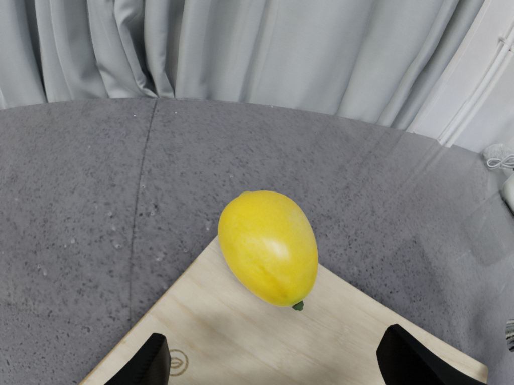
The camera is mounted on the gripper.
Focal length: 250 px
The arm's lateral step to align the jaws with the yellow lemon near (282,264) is 6 mm to the right.
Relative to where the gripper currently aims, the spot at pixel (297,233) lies 15 mm to the right and 27 mm up.
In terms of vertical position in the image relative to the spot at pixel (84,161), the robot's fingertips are further down.
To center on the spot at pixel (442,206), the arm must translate right.
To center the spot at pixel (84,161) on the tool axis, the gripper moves 208 mm to the left and 61 mm up.
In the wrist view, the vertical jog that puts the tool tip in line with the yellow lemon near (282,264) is 13 mm up.
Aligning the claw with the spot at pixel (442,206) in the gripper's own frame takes 318 mm to the right and 28 mm down.
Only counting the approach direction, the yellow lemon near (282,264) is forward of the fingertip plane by 51 mm.
